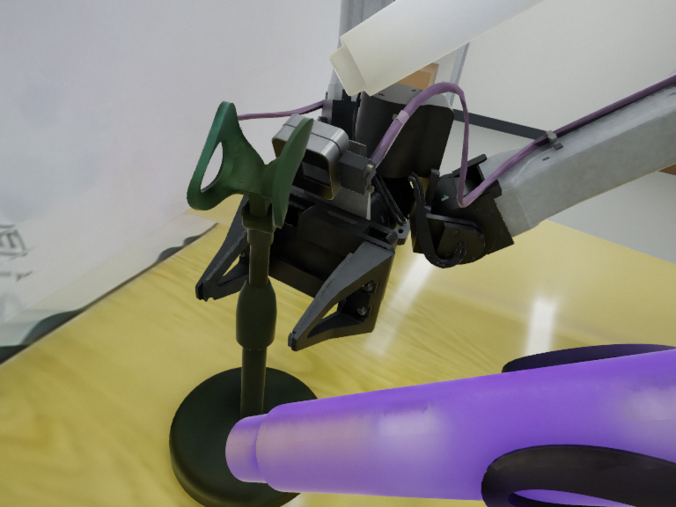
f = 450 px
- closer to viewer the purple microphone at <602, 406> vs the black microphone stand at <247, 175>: purple microphone
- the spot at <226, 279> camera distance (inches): 11.7
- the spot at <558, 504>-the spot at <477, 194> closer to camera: spot at <558, 504>
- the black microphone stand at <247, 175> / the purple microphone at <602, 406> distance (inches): 6.4
